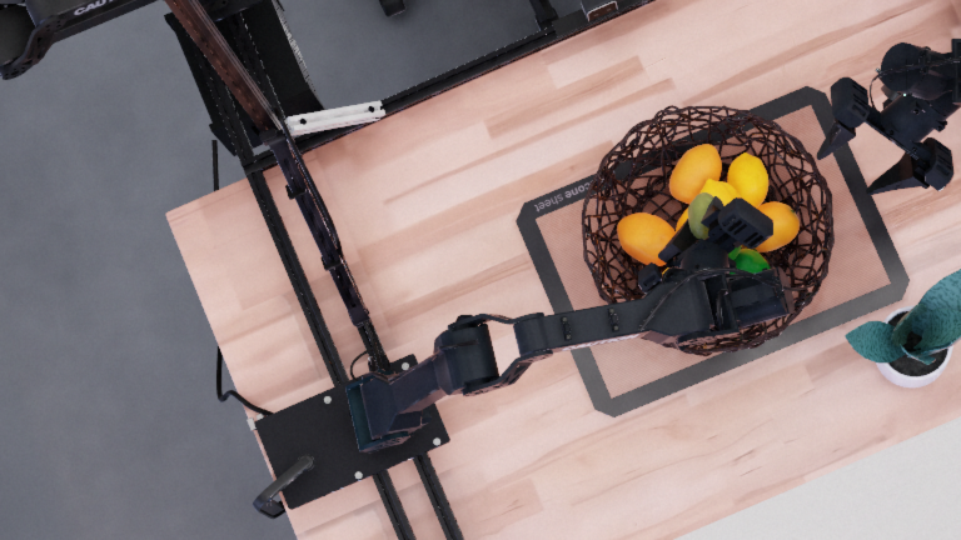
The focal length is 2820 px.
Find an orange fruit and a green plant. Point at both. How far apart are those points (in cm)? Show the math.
Orange fruit: pixel (685, 179), depth ≈ 353.4 cm
Green plant: pixel (925, 328), depth ≈ 343.0 cm
Difference in the image plane ≈ 33.9 cm
Depth difference = 353.4 - 343.0 = 10.4 cm
Distance = √(difference in the image plane² + depth difference²) = √(33.9² + 10.4²) = 35.5 cm
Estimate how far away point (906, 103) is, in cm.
330.5
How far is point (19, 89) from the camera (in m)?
4.57
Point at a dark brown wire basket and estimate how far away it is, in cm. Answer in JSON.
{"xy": [628, 151], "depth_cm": 351.8}
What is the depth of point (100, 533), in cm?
443.7
